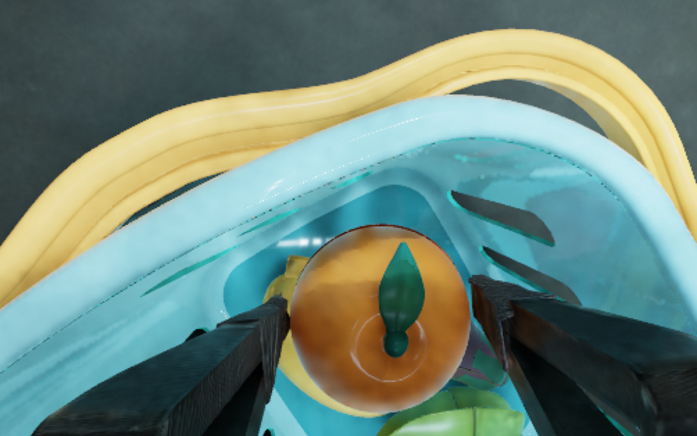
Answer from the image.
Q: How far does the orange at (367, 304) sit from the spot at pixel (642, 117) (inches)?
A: 3.2
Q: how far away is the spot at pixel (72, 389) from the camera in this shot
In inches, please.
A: 5.4
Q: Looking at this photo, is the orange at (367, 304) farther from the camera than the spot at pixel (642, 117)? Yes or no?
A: yes
